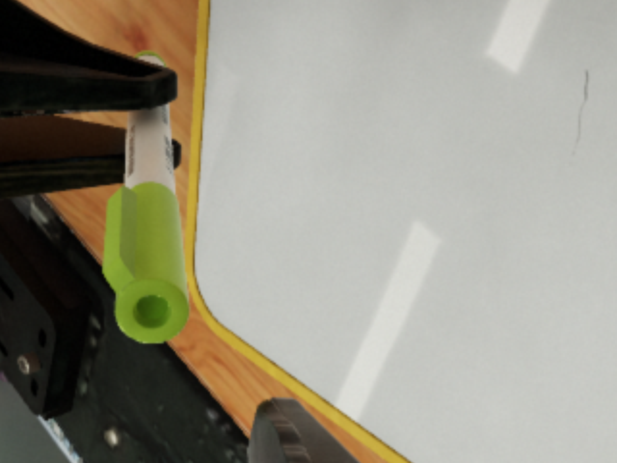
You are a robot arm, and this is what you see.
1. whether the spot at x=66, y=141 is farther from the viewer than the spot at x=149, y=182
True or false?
True
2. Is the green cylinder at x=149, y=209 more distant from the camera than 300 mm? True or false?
False
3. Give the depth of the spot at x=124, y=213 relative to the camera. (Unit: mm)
The depth is 182 mm.
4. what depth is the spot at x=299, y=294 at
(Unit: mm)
Around 397 mm.
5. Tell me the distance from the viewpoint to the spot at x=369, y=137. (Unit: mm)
It's roughly 352 mm from the lens.
